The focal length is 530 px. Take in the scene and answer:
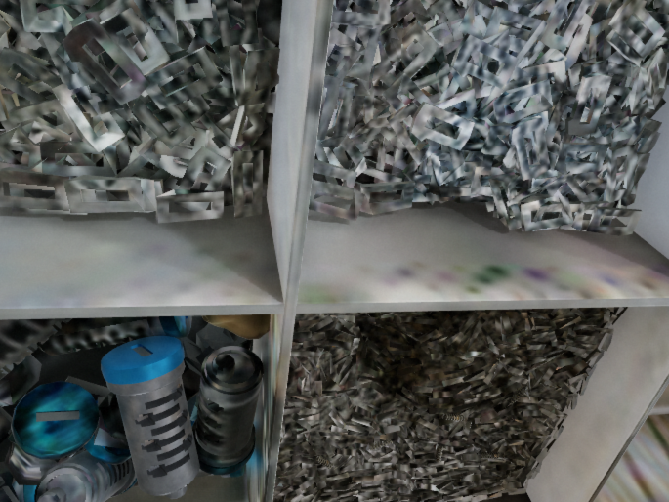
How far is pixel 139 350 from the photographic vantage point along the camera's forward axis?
10.6 cm

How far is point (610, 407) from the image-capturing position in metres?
0.124

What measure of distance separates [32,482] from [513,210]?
12.2cm

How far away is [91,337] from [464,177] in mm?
86

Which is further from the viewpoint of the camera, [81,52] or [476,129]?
[476,129]

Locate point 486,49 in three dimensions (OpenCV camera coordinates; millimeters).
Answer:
(27, -35, 92)

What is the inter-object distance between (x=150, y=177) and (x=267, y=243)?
25 mm

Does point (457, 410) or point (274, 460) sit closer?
point (274, 460)

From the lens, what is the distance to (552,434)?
0.479 ft

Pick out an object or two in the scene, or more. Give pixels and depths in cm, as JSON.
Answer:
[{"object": "blue capped grey cylinder", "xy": [169, 434], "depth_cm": 10.3}]

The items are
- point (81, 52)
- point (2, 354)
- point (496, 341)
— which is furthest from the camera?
point (496, 341)

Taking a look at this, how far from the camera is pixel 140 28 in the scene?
0.268ft

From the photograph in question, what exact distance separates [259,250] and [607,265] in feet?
0.225

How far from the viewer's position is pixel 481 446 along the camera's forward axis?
0.471 feet

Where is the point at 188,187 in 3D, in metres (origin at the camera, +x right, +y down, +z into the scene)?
(-0.026, -0.011, 0.094)

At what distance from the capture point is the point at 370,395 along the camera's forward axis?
0.422ft

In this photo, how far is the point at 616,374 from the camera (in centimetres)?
12.3

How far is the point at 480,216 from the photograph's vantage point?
11.4cm
